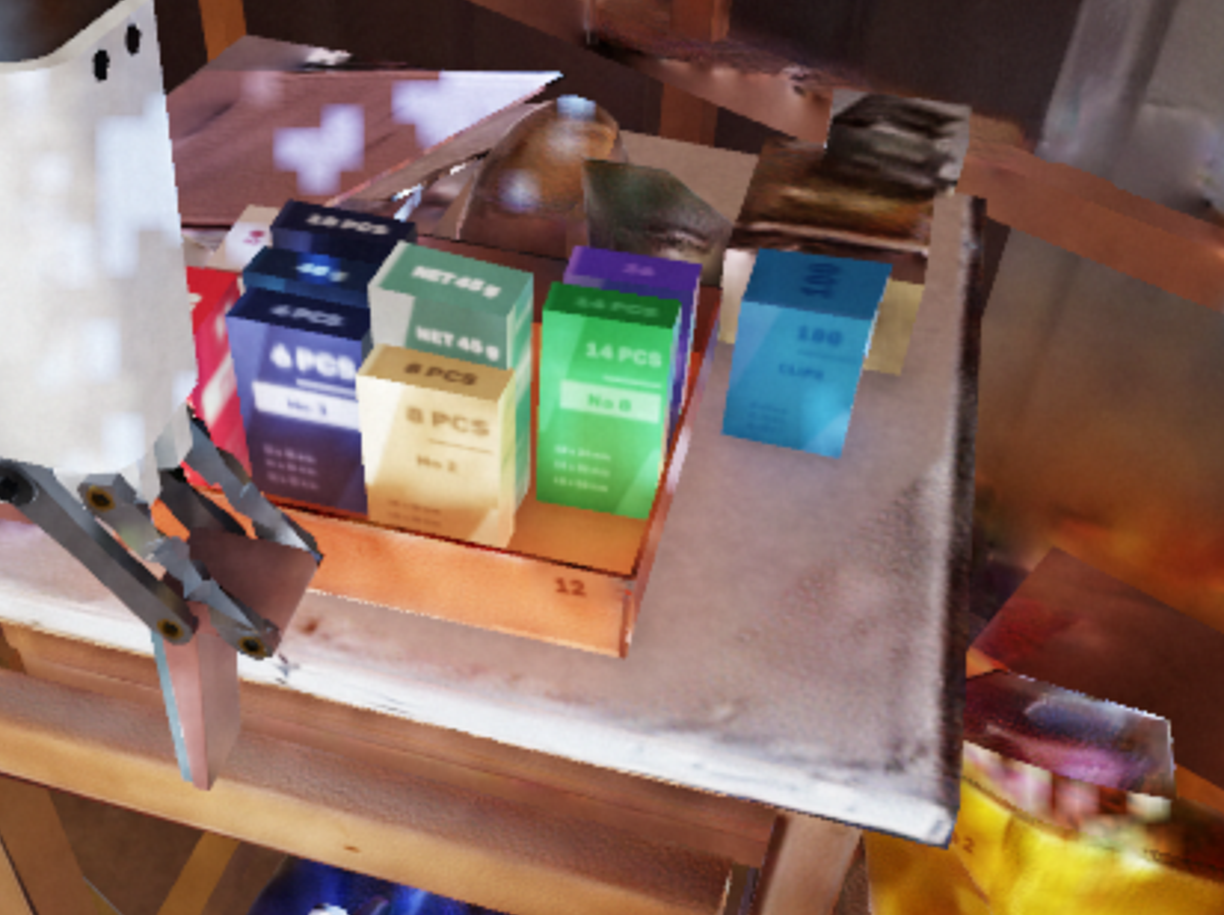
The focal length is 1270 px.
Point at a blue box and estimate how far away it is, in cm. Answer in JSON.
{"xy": [813, 333], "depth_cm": 54.5}
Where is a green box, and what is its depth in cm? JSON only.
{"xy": [502, 306], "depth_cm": 45.6}
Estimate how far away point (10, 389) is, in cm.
22.9
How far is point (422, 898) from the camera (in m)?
0.886
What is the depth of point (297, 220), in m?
0.509
